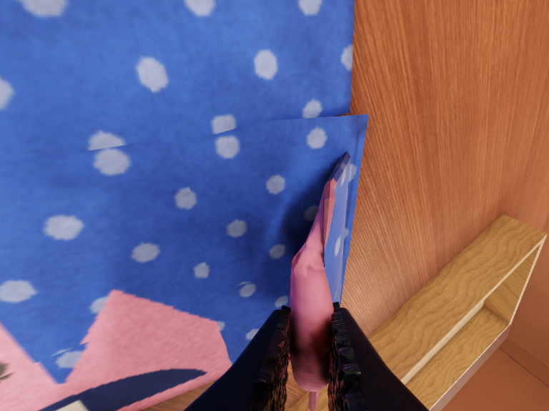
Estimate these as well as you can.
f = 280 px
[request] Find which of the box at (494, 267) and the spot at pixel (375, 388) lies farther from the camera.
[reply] the box at (494, 267)
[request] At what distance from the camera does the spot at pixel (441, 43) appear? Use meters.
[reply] about 0.131 meters
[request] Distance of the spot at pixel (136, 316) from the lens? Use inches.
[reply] about 4.8 inches
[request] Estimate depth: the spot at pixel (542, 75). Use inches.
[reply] about 7.4 inches
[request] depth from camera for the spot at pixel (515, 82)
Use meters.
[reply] about 0.175 meters
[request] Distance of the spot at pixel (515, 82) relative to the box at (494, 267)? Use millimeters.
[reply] about 167 millimeters
